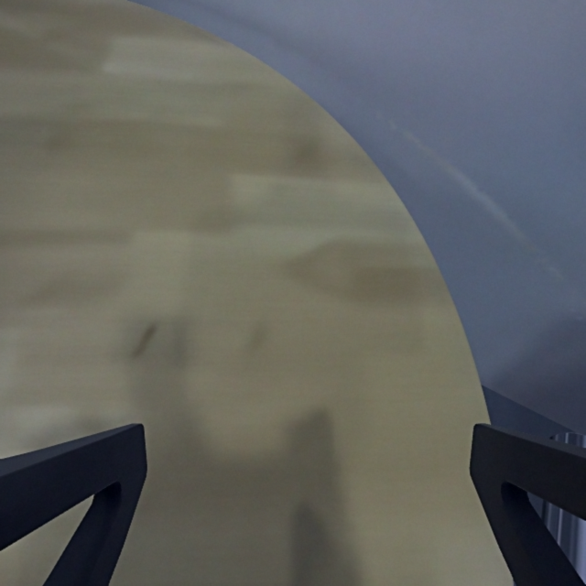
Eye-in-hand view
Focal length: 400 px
[INFO] distance from camera to the spot at (x=286, y=286): 23.5cm.
[INFO] the spot at (x=363, y=571) depth (from camera): 16.9cm.
[INFO] camera range to the spot at (x=298, y=424): 19.7cm.
[INFO] farther of the spot at (x=86, y=417) and the spot at (x=53, y=500): The spot at (x=86, y=417).
